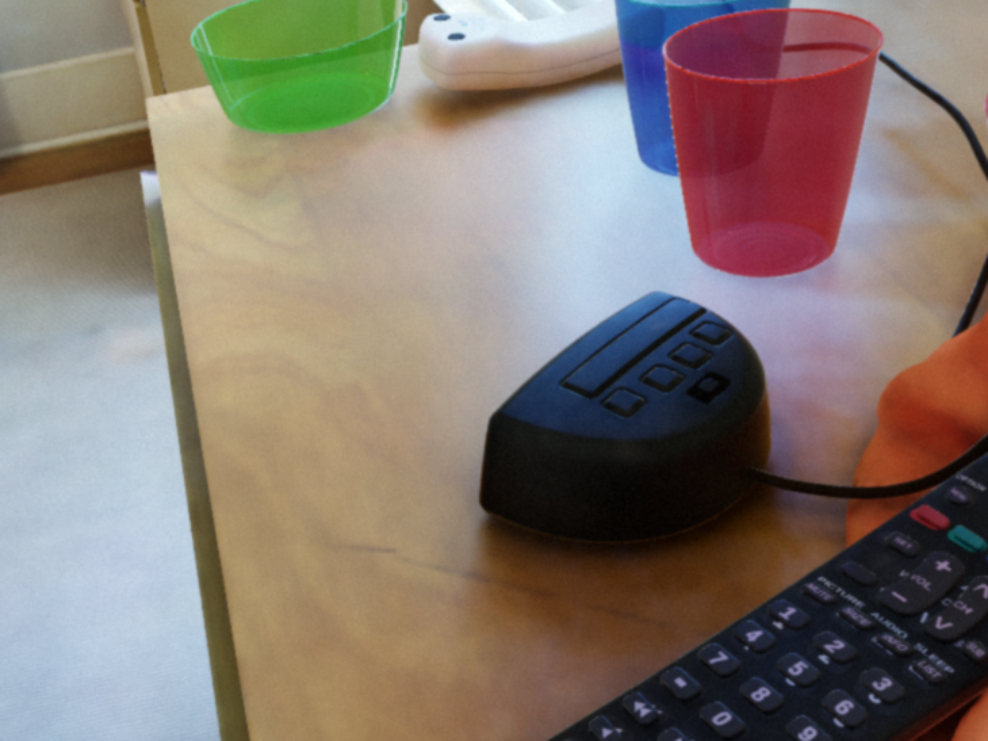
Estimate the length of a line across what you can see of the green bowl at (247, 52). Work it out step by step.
Real span: about 10.5 cm
Edge pixels: (207, 77), (401, 44)
Apparent span = sqrt((401 - 207)^2 + (77 - 44)^2) = 197 px
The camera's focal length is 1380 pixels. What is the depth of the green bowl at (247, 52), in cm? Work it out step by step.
Depth = focal length * real span / apparent span = 1380 * 10.5 / 197 = 73.6 cm
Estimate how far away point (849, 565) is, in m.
0.341
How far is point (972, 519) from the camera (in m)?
0.342
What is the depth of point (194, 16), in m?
2.038
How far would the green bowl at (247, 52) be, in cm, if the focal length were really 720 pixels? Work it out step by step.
Depth = focal length * real span / apparent span = 720 * 10.5 / 197 = 38.4 cm
